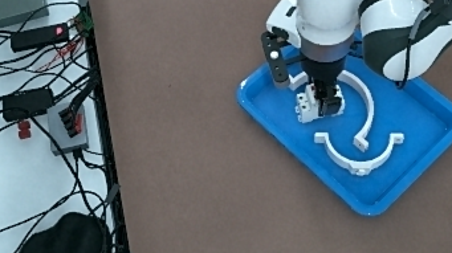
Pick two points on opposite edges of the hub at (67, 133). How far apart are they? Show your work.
Real span ≈ 9.2 cm
Opposite edges: (64, 103), (70, 152)
Apparent span = √((70 - 64)² + (152 - 103)²) = 49 px
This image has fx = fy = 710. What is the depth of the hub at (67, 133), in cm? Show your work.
Depth = focal length · real span / apparent span = 710 · 9.2 / 49 = 133.3 cm
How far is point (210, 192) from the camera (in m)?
1.199
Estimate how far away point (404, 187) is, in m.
1.158
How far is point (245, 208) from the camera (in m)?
1.182
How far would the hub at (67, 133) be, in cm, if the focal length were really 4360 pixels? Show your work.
Depth = focal length · real span / apparent span = 4360 · 9.2 / 49 = 818.6 cm
